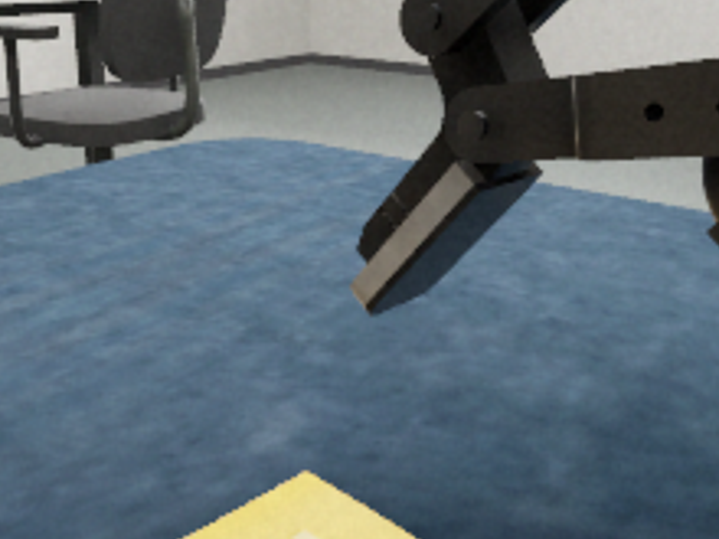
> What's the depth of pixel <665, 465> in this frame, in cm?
20.8 cm
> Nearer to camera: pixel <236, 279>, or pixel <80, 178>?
pixel <236, 279>
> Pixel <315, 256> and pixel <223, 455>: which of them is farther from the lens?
pixel <315, 256>
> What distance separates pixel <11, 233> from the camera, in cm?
35.6 cm
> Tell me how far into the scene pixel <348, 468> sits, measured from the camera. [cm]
20.2 cm
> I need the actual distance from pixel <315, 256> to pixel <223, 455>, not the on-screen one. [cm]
14.4 cm
